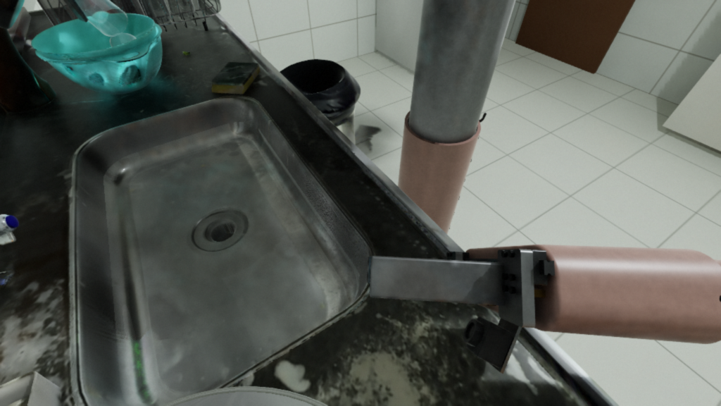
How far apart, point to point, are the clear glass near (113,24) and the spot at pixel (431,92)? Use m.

0.634

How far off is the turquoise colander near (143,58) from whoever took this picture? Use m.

0.640

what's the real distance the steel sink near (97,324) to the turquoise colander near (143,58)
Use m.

0.528

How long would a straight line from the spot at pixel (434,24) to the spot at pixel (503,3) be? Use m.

0.109

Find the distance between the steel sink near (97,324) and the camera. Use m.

0.372

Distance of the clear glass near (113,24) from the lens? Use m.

0.609

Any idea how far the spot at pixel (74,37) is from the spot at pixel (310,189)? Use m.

0.662

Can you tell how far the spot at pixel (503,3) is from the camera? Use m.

0.502

